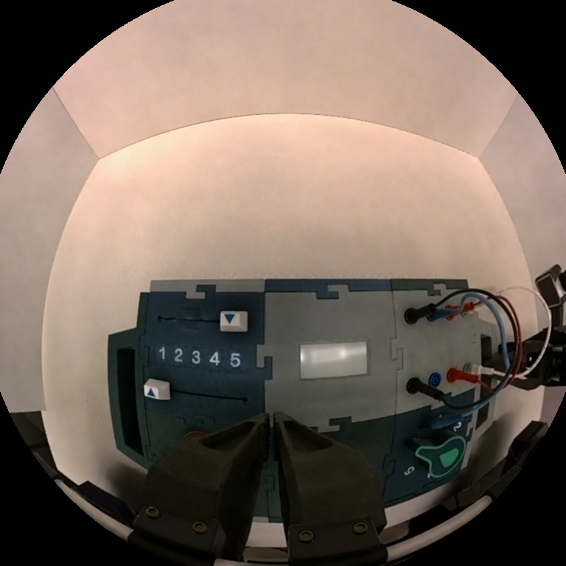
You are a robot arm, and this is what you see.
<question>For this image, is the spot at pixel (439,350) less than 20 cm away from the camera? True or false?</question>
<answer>true</answer>
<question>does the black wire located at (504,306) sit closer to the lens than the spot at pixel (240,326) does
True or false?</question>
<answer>true</answer>
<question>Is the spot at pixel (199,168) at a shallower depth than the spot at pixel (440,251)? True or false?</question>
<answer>false</answer>
